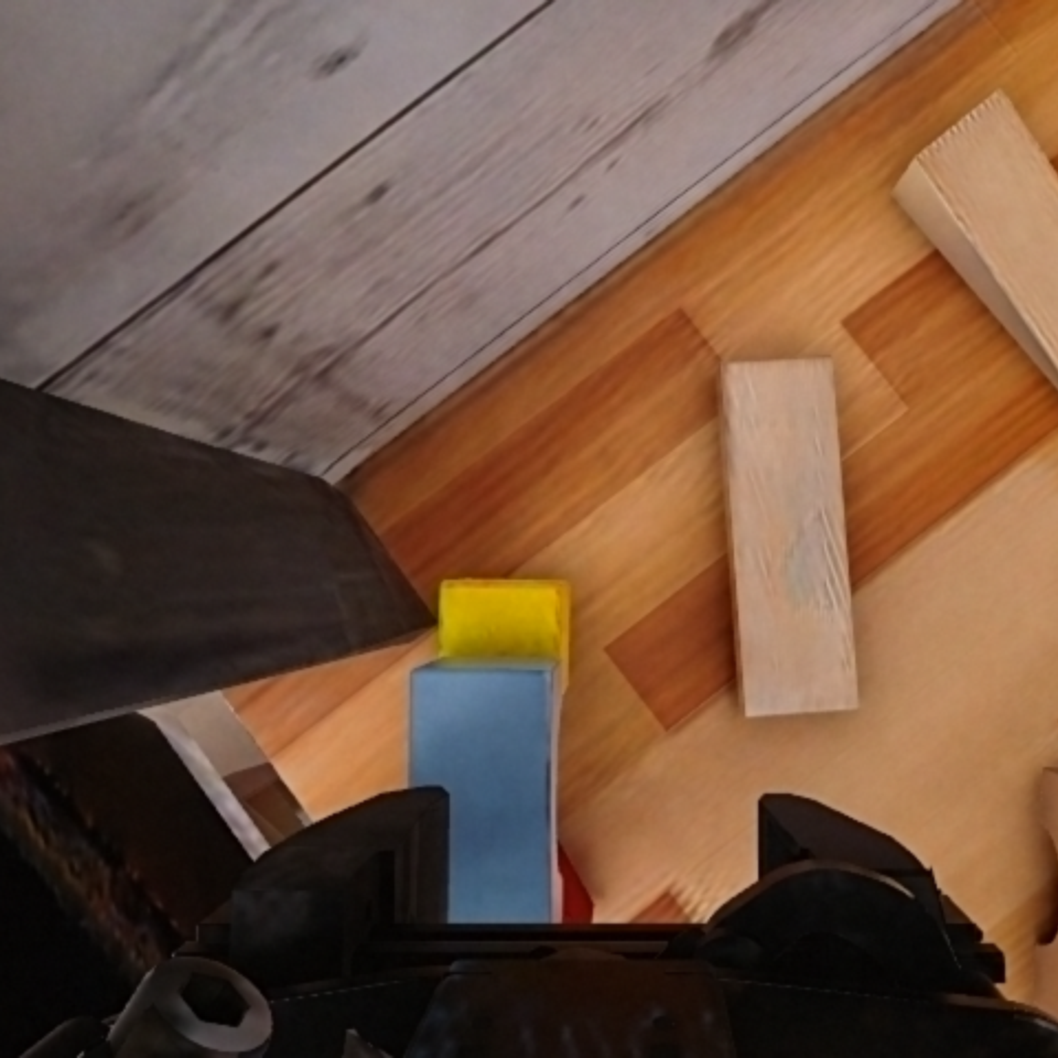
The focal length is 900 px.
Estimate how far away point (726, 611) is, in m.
0.240
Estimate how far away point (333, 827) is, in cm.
12.7
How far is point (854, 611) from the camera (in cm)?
24.0
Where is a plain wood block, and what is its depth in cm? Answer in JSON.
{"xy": [768, 463], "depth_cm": 22.7}
